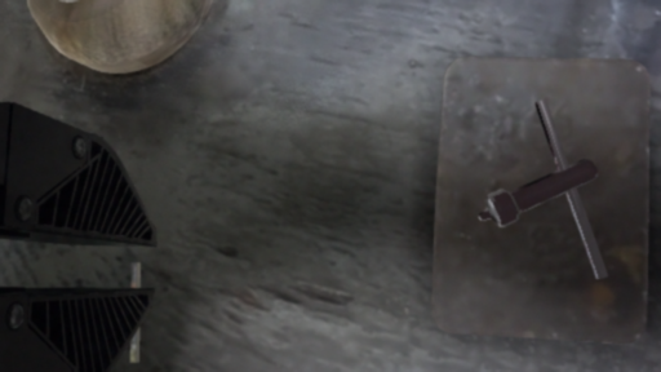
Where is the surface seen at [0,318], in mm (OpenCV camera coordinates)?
(-61, 24, 126)

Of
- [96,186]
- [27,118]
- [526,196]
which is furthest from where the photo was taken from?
[526,196]

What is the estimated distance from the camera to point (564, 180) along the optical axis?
197mm

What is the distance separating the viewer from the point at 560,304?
0.201m

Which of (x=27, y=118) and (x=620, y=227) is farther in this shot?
(x=620, y=227)

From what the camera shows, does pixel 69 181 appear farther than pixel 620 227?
No

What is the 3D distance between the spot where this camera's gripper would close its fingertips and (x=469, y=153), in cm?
11.3

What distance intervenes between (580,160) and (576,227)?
0.020 m

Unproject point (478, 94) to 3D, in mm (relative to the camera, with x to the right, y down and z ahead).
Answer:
(46, -28, 213)

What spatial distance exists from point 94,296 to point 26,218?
3.3cm

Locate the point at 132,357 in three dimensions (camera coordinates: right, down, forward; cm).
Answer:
(-6.9, 6.0, 23.8)

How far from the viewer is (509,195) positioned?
0.197 m

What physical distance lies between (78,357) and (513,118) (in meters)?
0.139

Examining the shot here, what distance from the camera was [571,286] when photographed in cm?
20.2

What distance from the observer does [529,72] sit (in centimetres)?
21.2

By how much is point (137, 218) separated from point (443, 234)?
90 mm

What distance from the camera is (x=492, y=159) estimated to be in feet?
0.689

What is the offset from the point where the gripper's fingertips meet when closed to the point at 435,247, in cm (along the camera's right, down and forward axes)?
(9.4, -1.0, 1.5)

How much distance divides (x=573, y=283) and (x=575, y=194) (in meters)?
0.026

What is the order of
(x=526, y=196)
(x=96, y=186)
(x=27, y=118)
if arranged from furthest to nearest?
(x=526, y=196), (x=96, y=186), (x=27, y=118)

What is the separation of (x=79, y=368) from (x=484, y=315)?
11.4cm

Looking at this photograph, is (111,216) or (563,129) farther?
(563,129)

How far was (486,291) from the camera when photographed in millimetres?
205

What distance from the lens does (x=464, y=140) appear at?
0.696 feet

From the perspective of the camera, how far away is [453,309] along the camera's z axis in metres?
0.206
